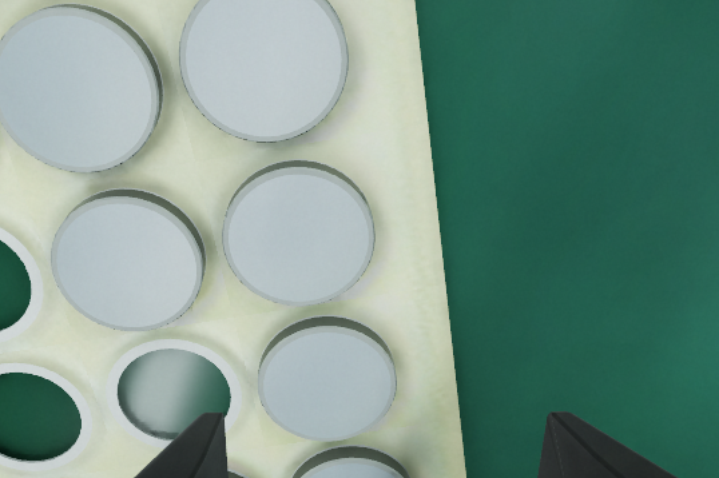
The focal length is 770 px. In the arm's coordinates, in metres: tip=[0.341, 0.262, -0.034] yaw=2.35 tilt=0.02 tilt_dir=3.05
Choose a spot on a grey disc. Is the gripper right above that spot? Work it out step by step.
Grey disc: pixel (326, 359)
Where the gripper would land: (364, 300)
Offset right in the picture ≈ -0.007 m
Offset up in the picture ≈ -0.010 m
Picture right, in the arm's axes = (cos(yaw), sin(yaw)) = (cos(2.35), sin(2.35)) = (-0.703, 0.711)
Picture up, in the arm's axes = (-sin(yaw), cos(yaw)) = (-0.711, -0.703)
Move = offset right * picture right + offset up * picture up = -0.007 * (-0.703, 0.711) + (-0.010) * (-0.711, -0.703) = (0.012, 0.002) m
Goal = tip + move = (0.341, 0.262) + (0.012, 0.002) = (0.353, 0.264) m
Length of the move = sqrt(0.012^2 + 0.002^2) = 0.012 m
Lined up (within 0.02 m)? 0.012 < 0.02, so yes
